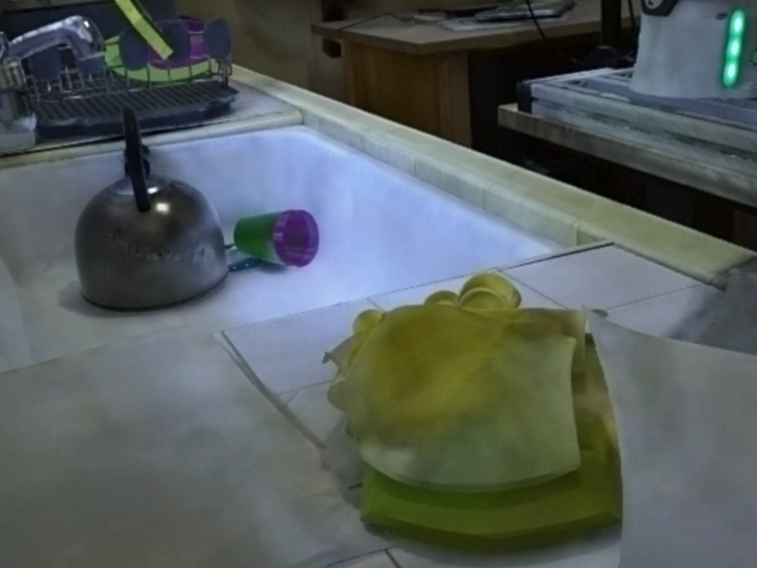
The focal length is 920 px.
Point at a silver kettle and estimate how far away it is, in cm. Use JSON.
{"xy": [112, 245], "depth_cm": 110.6}
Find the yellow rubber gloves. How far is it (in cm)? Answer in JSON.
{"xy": [518, 431], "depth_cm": 41.7}
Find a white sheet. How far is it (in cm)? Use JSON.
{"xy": [164, 501], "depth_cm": 43.6}
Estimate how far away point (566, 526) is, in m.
0.395
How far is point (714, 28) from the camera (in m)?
0.966
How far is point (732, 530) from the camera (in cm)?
36.0
